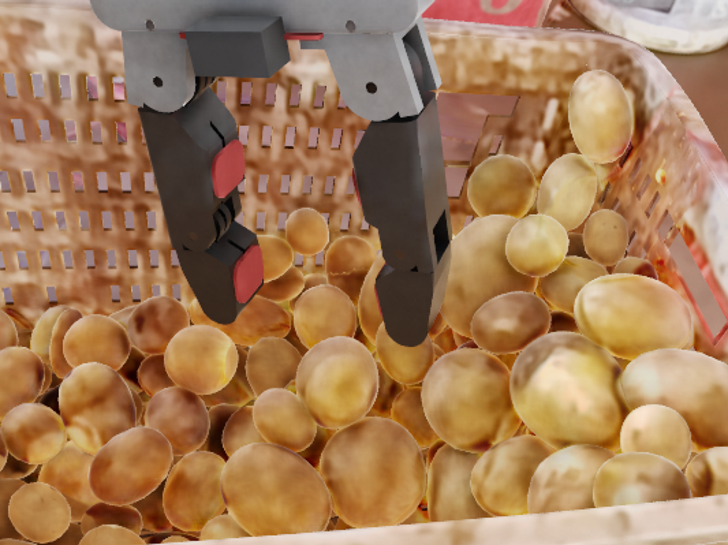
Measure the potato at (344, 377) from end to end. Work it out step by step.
Real span ~ 5.6 cm
Edge pixels: (303, 405), (374, 357)
Span in the image = sqrt((374 - 303)**2 + (405 - 357)**2) = 86 px
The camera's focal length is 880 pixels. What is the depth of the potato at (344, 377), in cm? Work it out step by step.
Distance = focal length * real span / span in the image = 880 * 5.6 / 86 = 57.3 cm
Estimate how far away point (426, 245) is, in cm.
46.9
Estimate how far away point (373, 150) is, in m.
0.447
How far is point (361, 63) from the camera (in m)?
0.422
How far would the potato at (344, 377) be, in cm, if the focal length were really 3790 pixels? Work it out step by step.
Distance = focal length * real span / span in the image = 3790 * 5.6 / 86 = 246.8 cm
